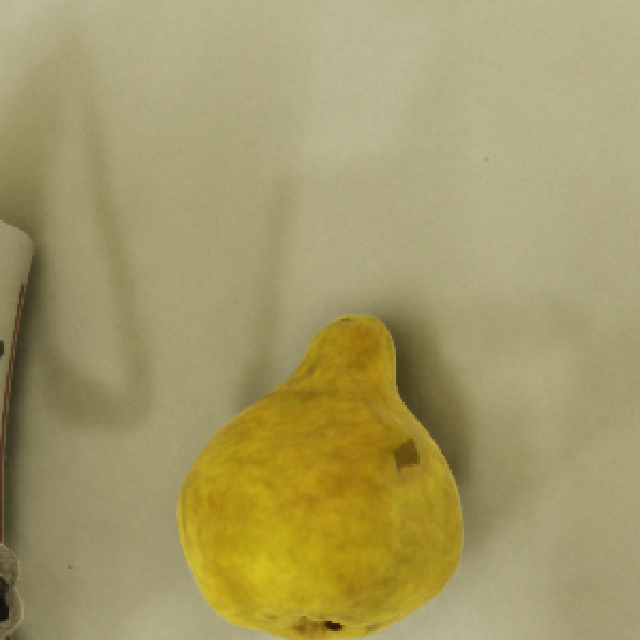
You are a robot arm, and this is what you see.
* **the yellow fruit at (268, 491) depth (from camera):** 14.1 centimetres
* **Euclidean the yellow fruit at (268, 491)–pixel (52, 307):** 16.2 centimetres
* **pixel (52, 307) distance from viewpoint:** 26.0 centimetres
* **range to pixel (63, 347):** 25.3 centimetres
